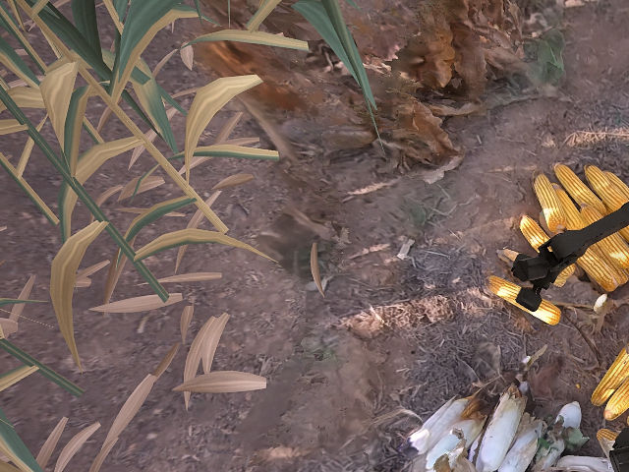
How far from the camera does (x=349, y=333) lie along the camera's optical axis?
2.398 metres

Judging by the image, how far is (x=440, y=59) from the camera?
261.0 cm

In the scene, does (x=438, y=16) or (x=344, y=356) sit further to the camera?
(x=438, y=16)

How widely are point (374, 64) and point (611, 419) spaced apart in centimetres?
142.5

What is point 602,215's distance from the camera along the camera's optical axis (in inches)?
98.16

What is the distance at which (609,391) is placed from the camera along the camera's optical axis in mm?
2293

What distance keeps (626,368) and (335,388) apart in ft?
2.581

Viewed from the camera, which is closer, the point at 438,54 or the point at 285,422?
the point at 285,422

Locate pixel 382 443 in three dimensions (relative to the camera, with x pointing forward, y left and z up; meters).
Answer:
(2.244, -0.179, -0.546)

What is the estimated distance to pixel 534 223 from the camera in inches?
97.73

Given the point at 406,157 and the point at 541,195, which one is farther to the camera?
the point at 406,157

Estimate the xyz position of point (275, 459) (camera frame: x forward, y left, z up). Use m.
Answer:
(2.253, 0.102, -0.589)

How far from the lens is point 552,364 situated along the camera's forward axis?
2349 mm

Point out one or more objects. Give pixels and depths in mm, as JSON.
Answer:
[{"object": "bare yellow ear", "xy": [543, 189], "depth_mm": 2544}, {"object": "unshucked ear", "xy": [533, 437], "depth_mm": 2209}]

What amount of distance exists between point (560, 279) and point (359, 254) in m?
0.594

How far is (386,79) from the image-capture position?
111.74 inches

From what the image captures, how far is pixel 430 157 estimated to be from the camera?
8.892ft

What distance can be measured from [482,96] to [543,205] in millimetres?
452
